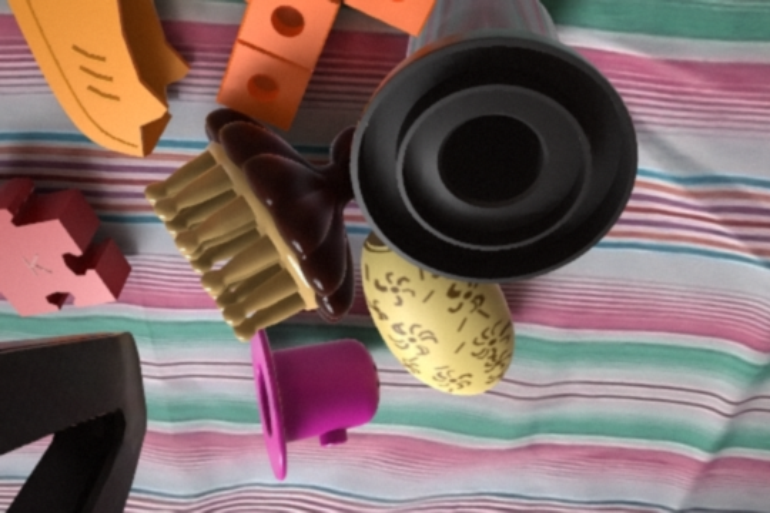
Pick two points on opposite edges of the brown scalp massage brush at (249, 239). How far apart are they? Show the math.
Real size ≈ 5.9 cm
Edges: (246, 340), (253, 118)
Size in pixels = sqrt((253 - 246)^2 + (340 - 118)^2) = 222 px
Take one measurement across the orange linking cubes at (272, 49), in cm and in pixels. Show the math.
Real size ≈ 2.0 cm
Edges: (238, 35), (315, 66)
Size in pixels = sqrt((315 - 238)^2 + (66 - 35)^2) = 83 px
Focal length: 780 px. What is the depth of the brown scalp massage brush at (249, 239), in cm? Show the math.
Distance = focal length * real size / size in pixels = 780 * 5.9 / 222 = 20.7 cm
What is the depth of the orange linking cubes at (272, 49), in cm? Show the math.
Distance = focal length * real size / size in pixels = 780 * 2.0 / 83 = 18.8 cm
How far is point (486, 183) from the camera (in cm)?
18.3
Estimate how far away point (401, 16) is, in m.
0.189
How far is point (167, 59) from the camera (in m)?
0.217
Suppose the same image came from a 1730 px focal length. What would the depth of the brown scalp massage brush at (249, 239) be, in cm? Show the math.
Distance = focal length * real size / size in pixels = 1730 * 5.9 / 222 = 46.0 cm
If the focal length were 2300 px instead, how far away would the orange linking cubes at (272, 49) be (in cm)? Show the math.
Distance = focal length * real size / size in pixels = 2300 * 2.0 / 83 = 55.4 cm
